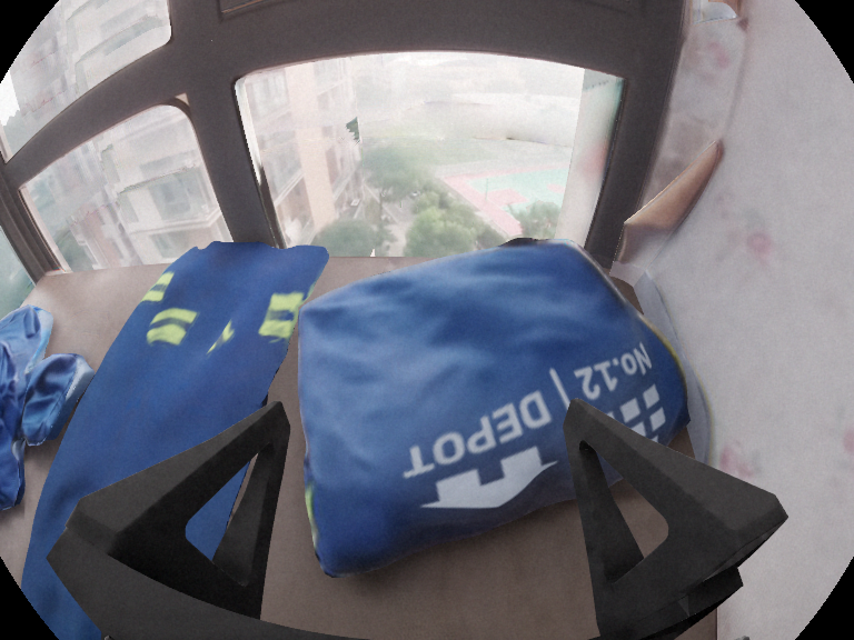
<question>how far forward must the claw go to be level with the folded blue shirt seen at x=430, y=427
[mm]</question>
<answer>The folded blue shirt seen at x=430, y=427: 80 mm.</answer>
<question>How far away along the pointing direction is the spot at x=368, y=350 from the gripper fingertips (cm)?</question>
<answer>It's 15.0 cm.</answer>
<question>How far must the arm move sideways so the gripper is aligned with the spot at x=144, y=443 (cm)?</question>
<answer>Estimate: 27.5 cm to the left.</answer>
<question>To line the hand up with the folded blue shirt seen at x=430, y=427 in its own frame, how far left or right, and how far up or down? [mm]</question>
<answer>Move the gripper 3 mm to the right and 89 mm down.</answer>
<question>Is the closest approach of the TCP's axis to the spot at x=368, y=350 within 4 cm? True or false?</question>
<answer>False</answer>
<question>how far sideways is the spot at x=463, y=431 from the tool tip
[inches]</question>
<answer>It comes to 1.0 in to the right.</answer>
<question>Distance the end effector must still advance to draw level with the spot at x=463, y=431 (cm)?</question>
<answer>7.6 cm in the pointing direction.</answer>
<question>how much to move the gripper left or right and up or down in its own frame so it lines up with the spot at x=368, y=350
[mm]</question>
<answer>The alignment correction needed for the spot at x=368, y=350 in gripper coordinates is 48 mm to the left and 73 mm down.</answer>
